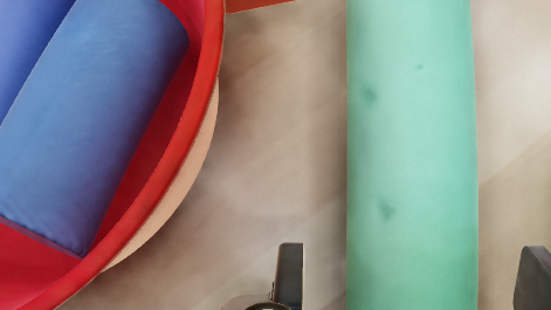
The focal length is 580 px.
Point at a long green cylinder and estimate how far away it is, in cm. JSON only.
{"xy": [429, 298], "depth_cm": 15.2}
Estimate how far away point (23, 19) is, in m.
0.153
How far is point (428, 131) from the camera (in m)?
0.153
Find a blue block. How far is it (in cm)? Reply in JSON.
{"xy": [57, 193], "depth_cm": 13.8}
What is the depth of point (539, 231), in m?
0.189
